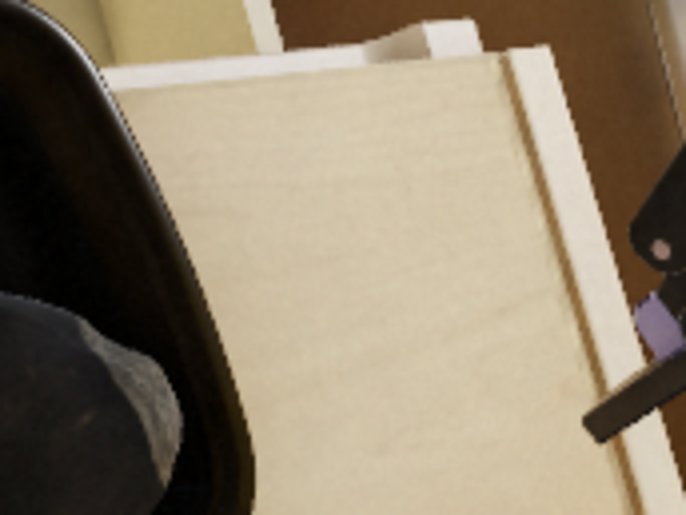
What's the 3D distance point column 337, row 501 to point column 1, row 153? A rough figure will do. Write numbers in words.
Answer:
Five inches.
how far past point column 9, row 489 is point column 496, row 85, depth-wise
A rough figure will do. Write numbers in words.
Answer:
Seven inches.
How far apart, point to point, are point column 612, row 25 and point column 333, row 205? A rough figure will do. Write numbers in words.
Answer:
Eight inches.
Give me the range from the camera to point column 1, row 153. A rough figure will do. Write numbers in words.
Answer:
Fifteen inches.
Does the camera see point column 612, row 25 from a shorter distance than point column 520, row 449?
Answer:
No.
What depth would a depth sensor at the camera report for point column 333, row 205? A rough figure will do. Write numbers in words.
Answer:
Eighteen inches.
